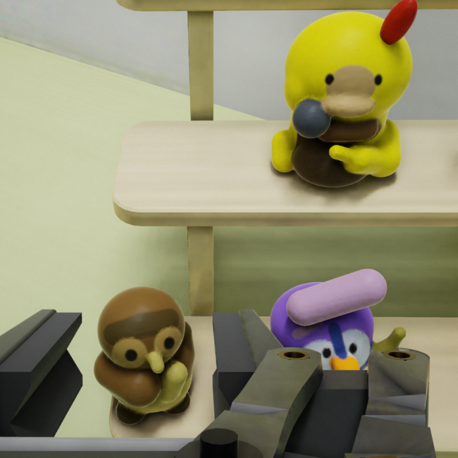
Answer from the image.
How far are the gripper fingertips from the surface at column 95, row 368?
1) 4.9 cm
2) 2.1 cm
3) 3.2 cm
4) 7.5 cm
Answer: 2
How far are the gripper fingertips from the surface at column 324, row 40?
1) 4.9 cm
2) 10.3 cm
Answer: 2
